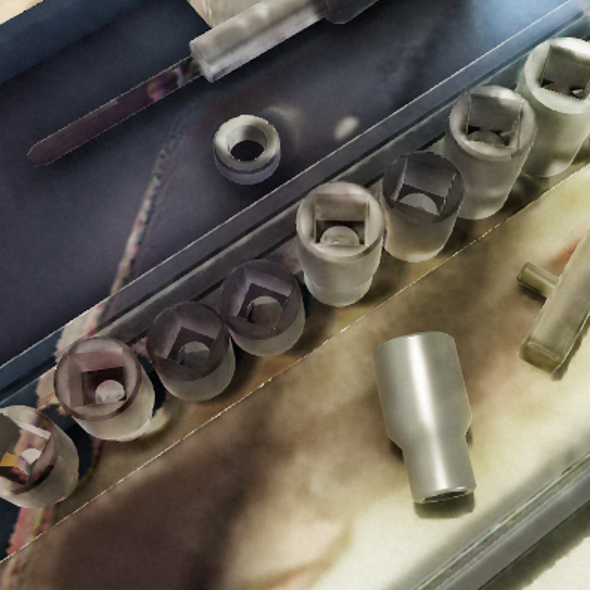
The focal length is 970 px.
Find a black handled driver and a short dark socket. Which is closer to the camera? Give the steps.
Black handled driver: at (291, 8), depth ≈ 28.7 cm
Short dark socket: at (169, 344), depth ≈ 24.8 cm
Compare the depths: 24.8 < 28.7
Closer to the camera: short dark socket
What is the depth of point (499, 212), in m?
0.28
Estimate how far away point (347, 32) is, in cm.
30.4
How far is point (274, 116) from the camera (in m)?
0.29
